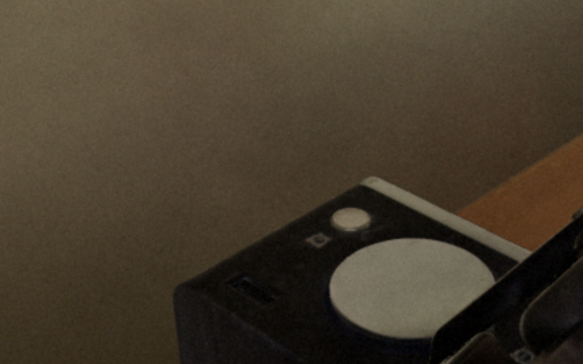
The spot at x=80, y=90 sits 620 mm from the camera.
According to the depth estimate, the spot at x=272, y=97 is 718 mm from the camera.
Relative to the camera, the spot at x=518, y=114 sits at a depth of 905 mm.
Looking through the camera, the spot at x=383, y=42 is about 769 mm away.
